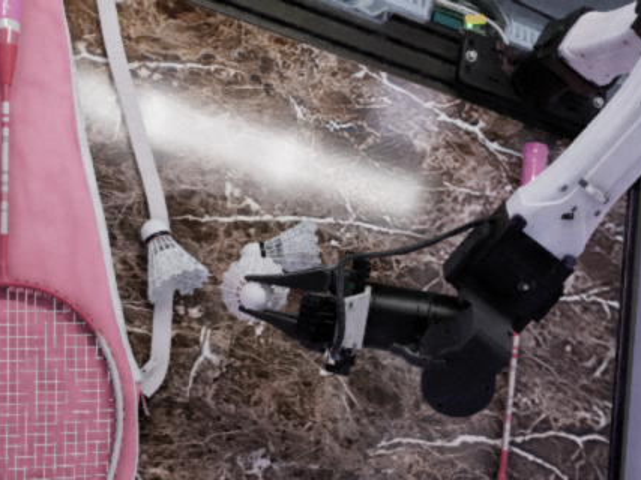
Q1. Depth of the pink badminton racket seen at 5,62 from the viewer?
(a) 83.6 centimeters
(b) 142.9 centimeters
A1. a

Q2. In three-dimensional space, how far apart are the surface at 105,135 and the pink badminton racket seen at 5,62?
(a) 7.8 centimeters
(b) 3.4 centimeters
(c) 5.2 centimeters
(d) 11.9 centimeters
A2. d

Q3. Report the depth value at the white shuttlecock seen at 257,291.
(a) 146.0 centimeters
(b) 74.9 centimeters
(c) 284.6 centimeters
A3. b

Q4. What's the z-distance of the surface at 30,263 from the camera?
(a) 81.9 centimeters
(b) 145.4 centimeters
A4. a

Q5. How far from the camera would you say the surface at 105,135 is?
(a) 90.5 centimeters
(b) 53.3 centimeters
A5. a

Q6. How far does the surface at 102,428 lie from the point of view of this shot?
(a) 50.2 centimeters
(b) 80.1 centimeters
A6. b

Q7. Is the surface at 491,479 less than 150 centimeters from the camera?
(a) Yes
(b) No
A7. a

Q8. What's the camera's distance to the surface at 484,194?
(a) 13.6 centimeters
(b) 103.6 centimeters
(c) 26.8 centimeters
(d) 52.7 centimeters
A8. b

